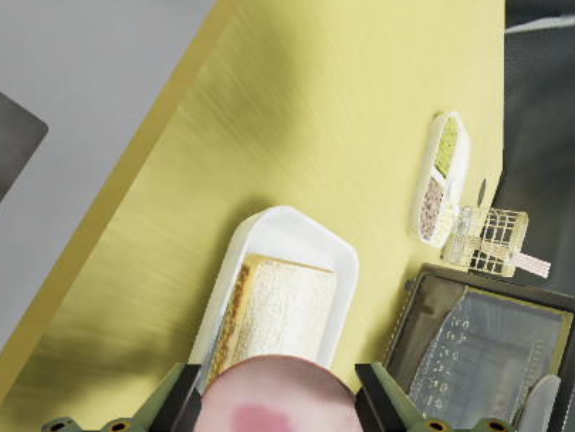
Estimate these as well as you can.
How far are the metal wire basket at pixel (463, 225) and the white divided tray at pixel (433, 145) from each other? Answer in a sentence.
Between the metal wire basket at pixel (463, 225) and the white divided tray at pixel (433, 145), the distance is 0.285 m.
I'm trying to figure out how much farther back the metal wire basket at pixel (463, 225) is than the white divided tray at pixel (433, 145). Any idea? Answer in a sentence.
Relative to the camera, the metal wire basket at pixel (463, 225) is deeper than the white divided tray at pixel (433, 145) by 0.220 m.
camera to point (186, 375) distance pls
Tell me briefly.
From the lens, point (186, 375) is about 0.146 m away.
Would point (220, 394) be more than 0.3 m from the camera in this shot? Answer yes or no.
No
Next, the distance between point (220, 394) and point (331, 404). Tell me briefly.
As the crow flies, point (220, 394) to point (331, 404) is 0.054 m.
